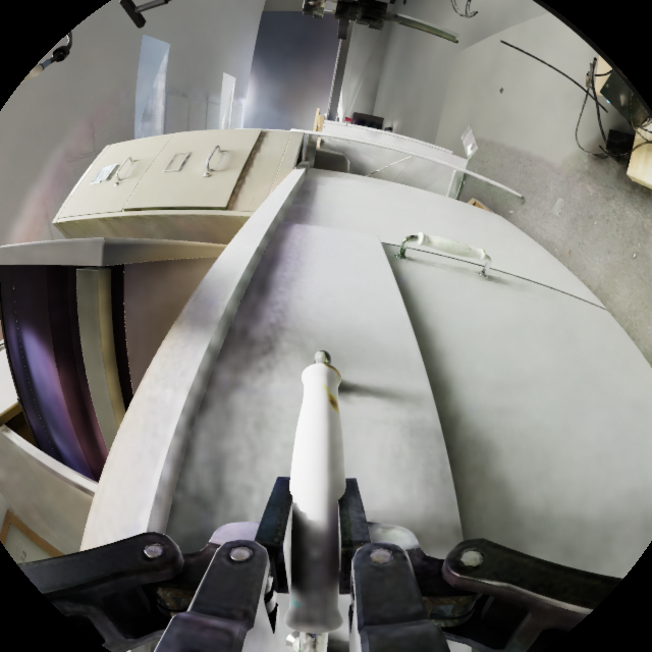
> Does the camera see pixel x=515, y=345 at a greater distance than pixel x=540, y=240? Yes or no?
No
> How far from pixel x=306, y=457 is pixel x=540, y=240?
Best guess: 109.3 centimetres.
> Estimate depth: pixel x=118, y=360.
I'd estimate 16.9 centimetres.
